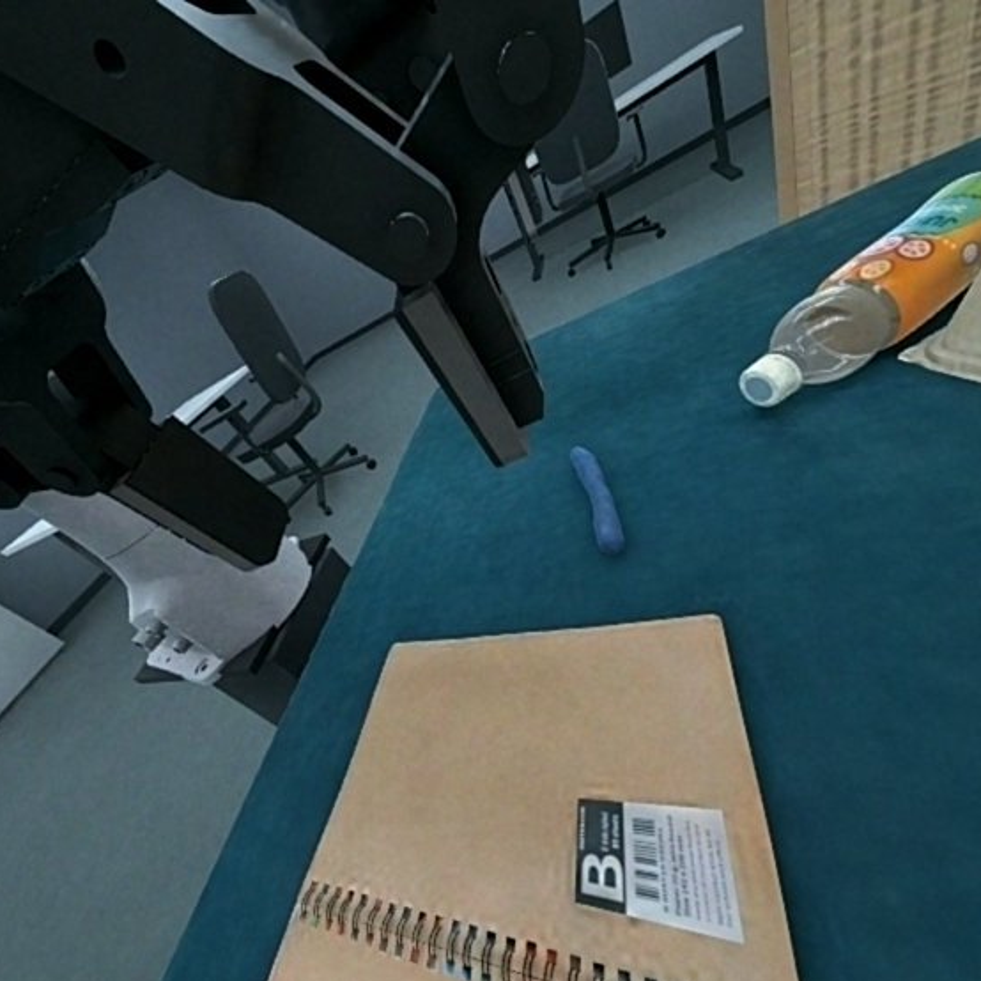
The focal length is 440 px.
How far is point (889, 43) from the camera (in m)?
0.585
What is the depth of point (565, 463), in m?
0.391
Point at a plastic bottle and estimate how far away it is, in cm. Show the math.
Pixel: (888, 270)
Edge pixels: (876, 242), (932, 315)
Span in pixels = √((932 - 876)² + (315 - 242)²) = 92 px
Actual span ≈ 5.8 cm
Depth = focal length × actual span / span in pixels = 440 × 5.8 / 92 = 27.7 cm
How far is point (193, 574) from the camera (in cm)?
39.0
